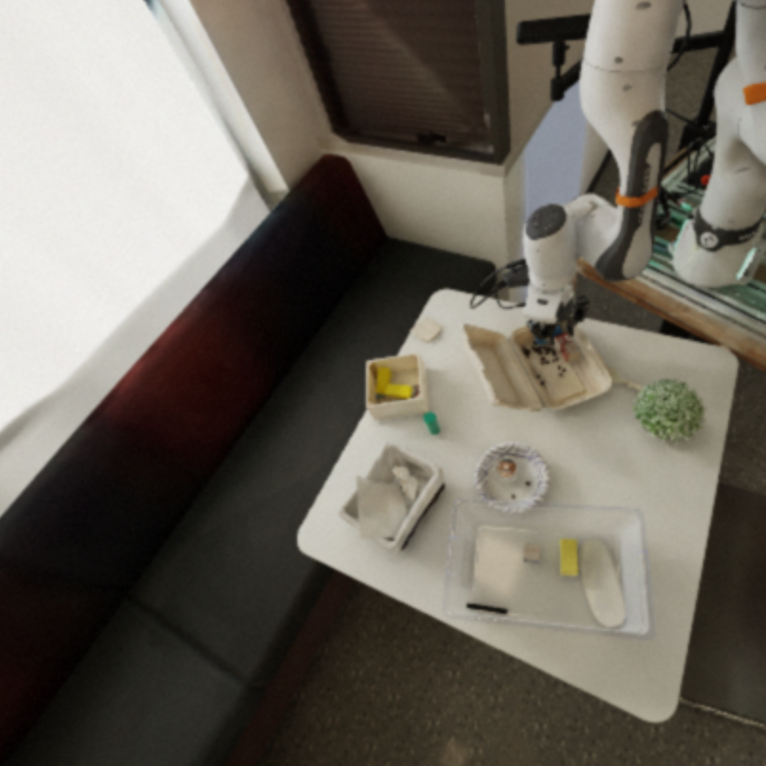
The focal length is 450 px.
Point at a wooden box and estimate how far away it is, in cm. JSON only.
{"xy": [418, 404], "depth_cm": 102.3}
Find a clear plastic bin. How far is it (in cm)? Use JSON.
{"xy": [532, 601], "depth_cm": 81.9}
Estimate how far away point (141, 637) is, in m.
1.169
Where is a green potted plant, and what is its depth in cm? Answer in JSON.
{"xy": [673, 406], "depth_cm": 82.9}
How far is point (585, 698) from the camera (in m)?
1.328
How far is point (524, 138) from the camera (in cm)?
131.8
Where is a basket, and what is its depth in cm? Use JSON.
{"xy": [397, 452], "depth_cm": 93.9}
